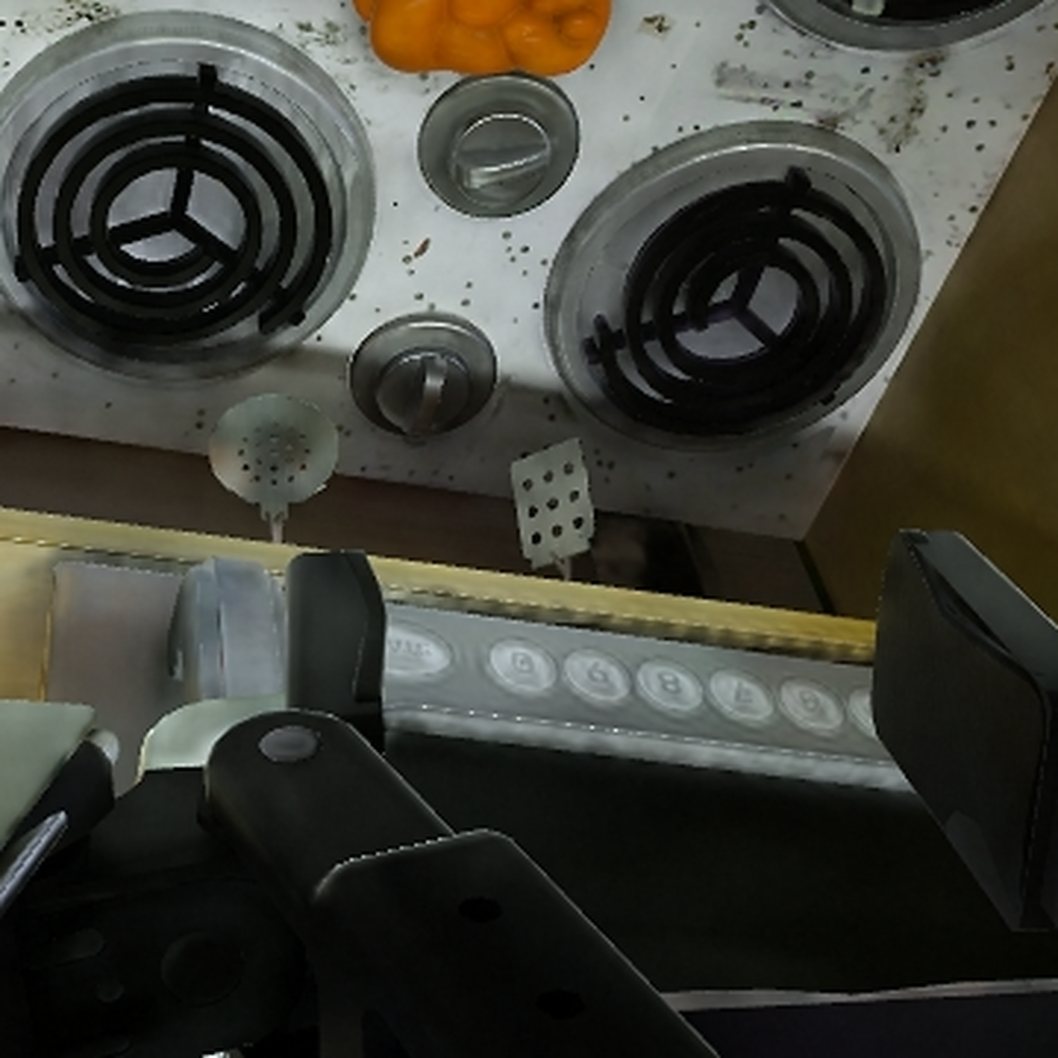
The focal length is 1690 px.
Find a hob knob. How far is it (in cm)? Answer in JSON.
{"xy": [409, 380], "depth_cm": 61.0}
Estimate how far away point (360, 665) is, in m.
0.138
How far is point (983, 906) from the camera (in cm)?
34.3
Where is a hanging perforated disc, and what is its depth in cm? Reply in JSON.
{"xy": [315, 465], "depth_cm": 54.6}
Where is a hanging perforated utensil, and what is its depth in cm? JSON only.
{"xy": [536, 524], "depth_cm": 56.4}
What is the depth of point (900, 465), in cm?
62.8
